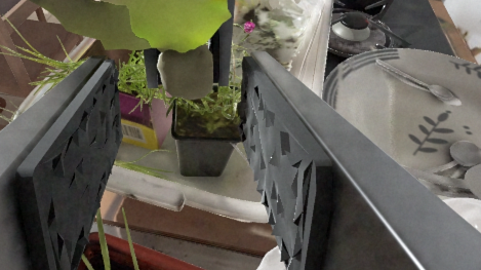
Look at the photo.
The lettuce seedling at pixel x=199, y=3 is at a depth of 95mm.
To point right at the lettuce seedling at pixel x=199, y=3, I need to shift 5mm right and 23mm up.
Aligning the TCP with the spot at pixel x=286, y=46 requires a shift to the right.
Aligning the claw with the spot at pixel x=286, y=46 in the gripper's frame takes 150mm right and 78mm down.
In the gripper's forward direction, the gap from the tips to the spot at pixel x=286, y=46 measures 409mm.
